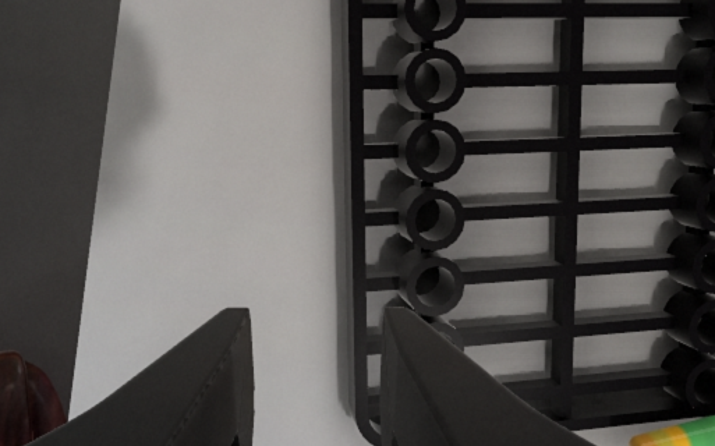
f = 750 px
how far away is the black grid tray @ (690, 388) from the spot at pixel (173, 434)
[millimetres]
168
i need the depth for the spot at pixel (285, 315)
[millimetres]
170
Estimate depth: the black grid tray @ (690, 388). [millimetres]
185
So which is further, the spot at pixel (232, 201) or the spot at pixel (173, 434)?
spot at pixel (232, 201)
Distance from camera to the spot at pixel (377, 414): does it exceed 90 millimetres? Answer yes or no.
Yes
